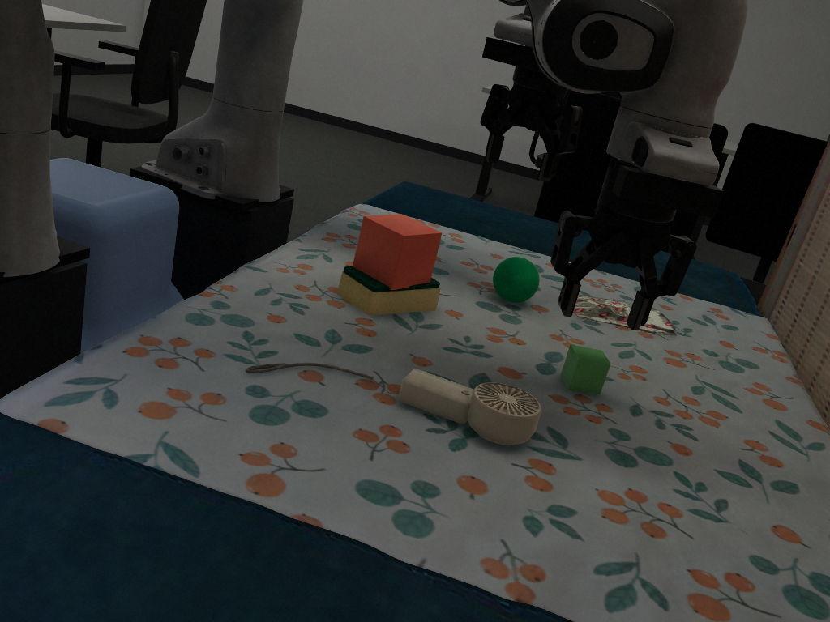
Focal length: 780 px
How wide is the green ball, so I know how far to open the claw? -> Approx. 62 millimetres
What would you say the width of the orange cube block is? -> Approx. 95 millimetres
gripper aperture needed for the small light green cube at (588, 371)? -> Approx. 49 millimetres
